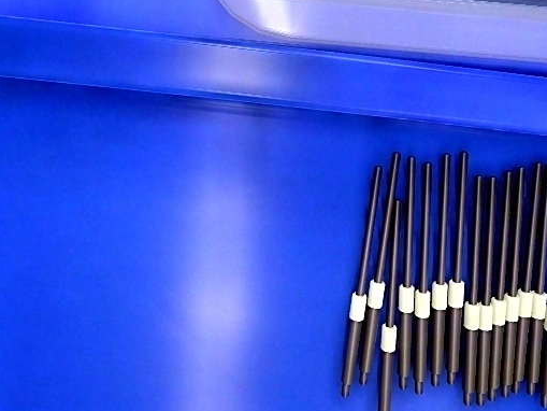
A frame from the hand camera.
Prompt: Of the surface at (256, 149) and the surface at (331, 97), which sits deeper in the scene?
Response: Of the surface at (256, 149) and the surface at (331, 97), the one with the larger depth is the surface at (256, 149).

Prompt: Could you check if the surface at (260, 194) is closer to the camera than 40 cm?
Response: yes

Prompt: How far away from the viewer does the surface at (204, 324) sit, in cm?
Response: Judging by eye, the surface at (204, 324) is 19.8 cm from the camera.

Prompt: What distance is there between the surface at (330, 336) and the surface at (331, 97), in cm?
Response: From the surface at (330, 336) to the surface at (331, 97) it is 10.2 cm.

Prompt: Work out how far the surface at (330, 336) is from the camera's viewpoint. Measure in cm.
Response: The distance between the lens and the surface at (330, 336) is 20.1 cm.

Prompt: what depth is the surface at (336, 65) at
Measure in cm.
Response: The distance between the camera and the surface at (336, 65) comes out to 13.5 cm.

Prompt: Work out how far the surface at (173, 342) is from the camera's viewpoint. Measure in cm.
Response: Seen from the camera, the surface at (173, 342) lies at a depth of 19.9 cm.

